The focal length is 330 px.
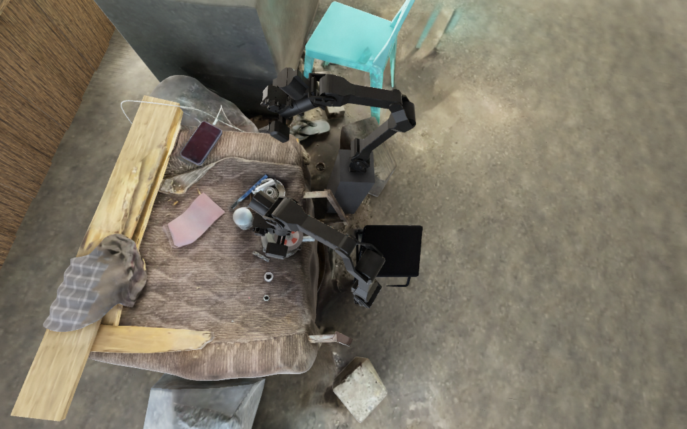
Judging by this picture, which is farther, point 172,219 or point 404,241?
point 404,241

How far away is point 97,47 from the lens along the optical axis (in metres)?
1.828

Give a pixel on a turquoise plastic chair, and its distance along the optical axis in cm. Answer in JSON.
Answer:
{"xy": [372, 50], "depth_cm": 148.0}

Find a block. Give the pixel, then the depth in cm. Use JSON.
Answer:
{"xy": [364, 395], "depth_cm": 129.0}

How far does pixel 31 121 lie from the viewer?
5.004ft

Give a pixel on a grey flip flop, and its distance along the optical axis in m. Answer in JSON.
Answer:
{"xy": [302, 131], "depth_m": 1.790}

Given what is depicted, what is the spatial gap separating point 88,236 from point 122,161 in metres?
0.257

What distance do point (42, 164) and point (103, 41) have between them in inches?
30.92

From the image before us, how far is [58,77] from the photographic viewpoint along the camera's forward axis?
1616 mm

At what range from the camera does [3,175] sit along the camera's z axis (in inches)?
56.32

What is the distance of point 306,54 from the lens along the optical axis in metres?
1.509

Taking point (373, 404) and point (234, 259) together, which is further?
point (373, 404)

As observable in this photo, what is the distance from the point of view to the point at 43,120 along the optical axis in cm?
158.4

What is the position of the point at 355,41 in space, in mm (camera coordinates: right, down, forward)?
(53, -780, 1492)

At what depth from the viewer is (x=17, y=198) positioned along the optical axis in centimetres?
151.8

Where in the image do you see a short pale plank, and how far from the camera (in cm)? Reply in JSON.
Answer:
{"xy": [170, 340], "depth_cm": 96.1}

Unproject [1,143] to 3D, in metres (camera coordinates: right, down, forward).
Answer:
(-1.452, -0.300, 1.400)

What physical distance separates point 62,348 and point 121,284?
0.208 m

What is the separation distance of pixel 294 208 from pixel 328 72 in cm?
136.5

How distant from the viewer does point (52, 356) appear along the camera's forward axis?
0.889m

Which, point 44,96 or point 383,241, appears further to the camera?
point 44,96

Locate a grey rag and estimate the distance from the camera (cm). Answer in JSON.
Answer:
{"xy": [112, 275], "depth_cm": 94.9}
